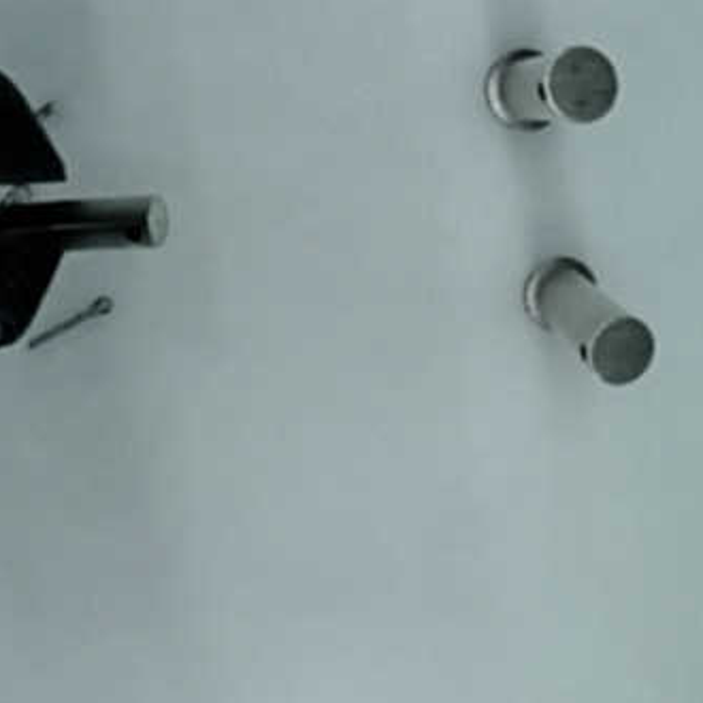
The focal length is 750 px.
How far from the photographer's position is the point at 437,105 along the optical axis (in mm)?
234

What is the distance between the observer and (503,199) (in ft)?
0.80

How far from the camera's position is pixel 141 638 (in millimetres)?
304

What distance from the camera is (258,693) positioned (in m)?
0.31

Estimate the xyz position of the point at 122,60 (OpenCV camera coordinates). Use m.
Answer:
(-0.077, -0.097, 0.229)

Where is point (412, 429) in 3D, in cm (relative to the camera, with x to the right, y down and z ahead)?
(2.2, 2.8, 27.1)

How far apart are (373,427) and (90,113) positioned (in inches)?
5.89

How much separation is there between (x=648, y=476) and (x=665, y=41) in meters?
0.16

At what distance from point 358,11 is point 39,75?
11.3cm

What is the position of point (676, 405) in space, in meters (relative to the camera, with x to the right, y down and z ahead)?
(0.125, 0.023, 0.268)

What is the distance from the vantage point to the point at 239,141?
23.8 cm

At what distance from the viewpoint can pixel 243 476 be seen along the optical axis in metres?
0.28

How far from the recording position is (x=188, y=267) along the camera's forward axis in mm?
252

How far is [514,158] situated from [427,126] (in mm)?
31

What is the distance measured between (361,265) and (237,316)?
0.05m

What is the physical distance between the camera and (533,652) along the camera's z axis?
0.31 metres

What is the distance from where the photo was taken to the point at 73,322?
25.5cm
